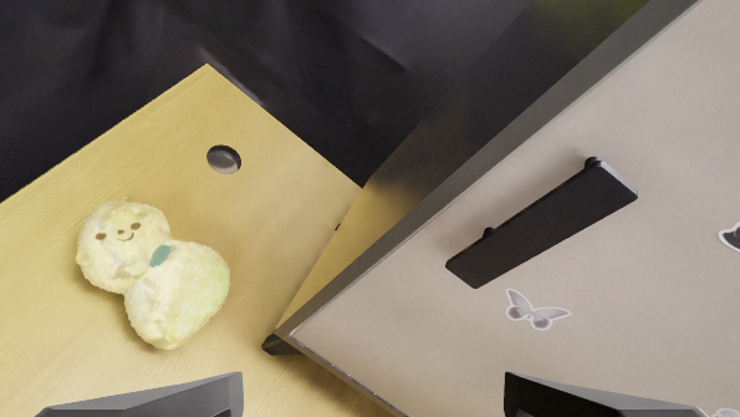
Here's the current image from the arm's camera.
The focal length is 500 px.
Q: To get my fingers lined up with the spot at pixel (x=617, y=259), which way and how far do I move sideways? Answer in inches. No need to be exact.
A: 7 right
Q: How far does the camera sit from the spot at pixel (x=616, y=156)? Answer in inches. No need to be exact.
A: 12
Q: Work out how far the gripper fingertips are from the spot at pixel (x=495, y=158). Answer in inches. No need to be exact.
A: 8
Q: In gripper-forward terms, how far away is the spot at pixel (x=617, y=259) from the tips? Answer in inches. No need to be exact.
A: 7
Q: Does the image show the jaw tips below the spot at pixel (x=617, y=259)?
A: yes
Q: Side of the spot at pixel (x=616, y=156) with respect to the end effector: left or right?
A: right
